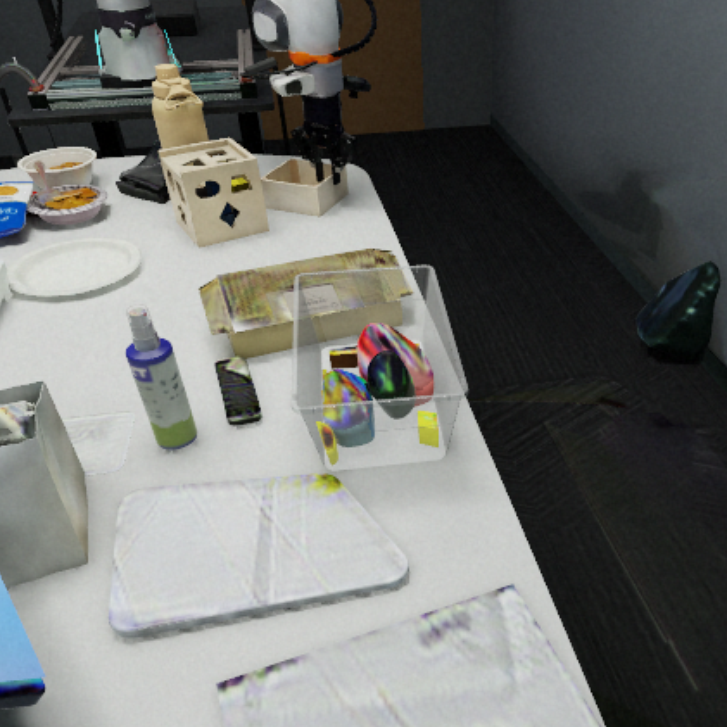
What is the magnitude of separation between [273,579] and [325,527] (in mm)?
85

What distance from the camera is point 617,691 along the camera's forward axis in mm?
1362

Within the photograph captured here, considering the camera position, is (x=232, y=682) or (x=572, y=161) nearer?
(x=232, y=682)

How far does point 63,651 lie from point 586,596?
3.882ft

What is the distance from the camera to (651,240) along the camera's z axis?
2.544 meters

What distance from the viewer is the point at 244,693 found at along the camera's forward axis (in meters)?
0.652

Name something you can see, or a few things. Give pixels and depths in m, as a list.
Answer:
- grey box (23, 510): 0.783 m
- white bin lid (158, 568): 0.781 m
- spray bottle (166, 410): 0.927 m
- clear plastic bin (328, 315): 1.116 m

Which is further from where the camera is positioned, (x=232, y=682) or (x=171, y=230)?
(x=171, y=230)

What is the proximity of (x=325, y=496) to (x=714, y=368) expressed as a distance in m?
1.787

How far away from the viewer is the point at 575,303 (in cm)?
265.2

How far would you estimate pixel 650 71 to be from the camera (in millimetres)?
2439

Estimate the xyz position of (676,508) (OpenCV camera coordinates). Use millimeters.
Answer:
(809, 374, 1759)

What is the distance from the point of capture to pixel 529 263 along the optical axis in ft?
9.630

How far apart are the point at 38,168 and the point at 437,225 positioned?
1.918m

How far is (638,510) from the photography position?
1.767 metres

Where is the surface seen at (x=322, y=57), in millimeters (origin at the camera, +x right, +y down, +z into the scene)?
(-62, -539, 1394)

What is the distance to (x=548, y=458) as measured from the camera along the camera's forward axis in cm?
196.2
